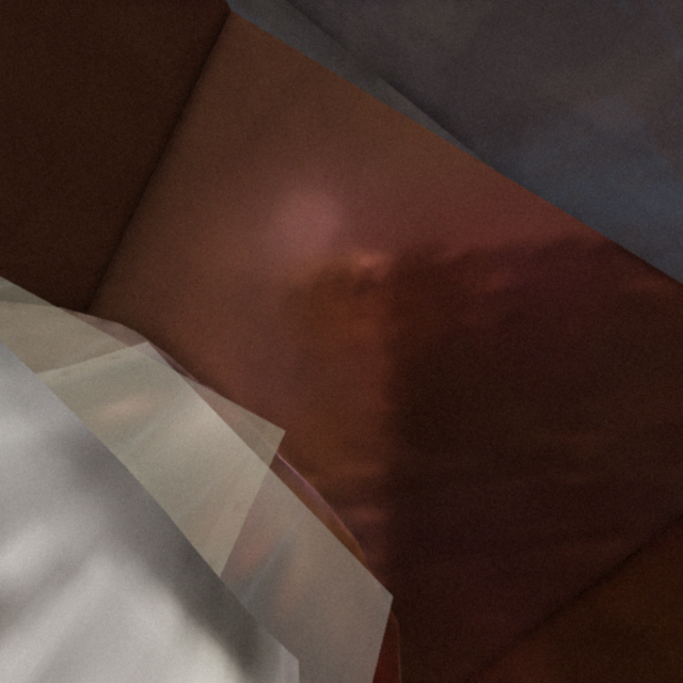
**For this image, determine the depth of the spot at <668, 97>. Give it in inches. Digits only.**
10.2

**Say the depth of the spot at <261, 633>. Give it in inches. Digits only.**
2.5

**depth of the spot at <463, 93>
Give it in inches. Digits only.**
15.3

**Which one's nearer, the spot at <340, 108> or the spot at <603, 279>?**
spot at <603, 279>

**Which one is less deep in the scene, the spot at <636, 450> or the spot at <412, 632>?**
spot at <636, 450>

